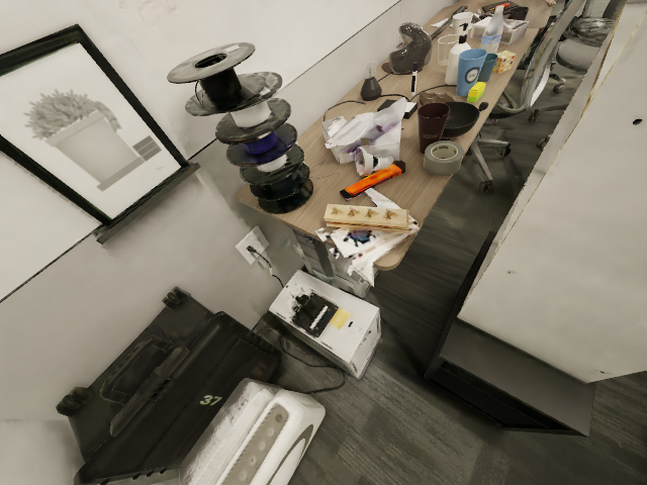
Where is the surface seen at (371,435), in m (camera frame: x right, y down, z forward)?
(0.192, 0.776, 0.994)

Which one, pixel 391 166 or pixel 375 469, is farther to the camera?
pixel 375 469

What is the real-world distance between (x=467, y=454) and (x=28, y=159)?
151.0 cm

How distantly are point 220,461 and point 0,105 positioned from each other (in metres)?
0.922

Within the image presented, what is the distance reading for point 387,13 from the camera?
123.5 centimetres

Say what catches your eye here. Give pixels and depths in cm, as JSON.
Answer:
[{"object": "air purifier", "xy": [240, 432], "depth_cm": 70.4}, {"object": "framed drawing", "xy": [103, 133], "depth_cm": 56.0}, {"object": "filament spool", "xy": [204, 102], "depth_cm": 57.2}]

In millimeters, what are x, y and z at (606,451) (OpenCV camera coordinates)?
(961, 710, 843)

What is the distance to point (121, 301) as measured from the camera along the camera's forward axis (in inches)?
29.76

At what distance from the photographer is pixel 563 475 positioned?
83.1cm

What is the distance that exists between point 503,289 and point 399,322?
2.507 ft

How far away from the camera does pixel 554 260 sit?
1.307 feet

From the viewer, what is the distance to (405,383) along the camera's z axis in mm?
1073

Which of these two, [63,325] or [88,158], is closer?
[88,158]

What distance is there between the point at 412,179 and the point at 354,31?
814 millimetres

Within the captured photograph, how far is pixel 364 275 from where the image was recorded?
24.02 inches

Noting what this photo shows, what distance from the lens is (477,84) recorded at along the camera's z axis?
93.7 cm

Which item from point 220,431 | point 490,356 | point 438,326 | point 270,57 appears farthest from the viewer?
point 438,326

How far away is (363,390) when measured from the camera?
42.91 inches
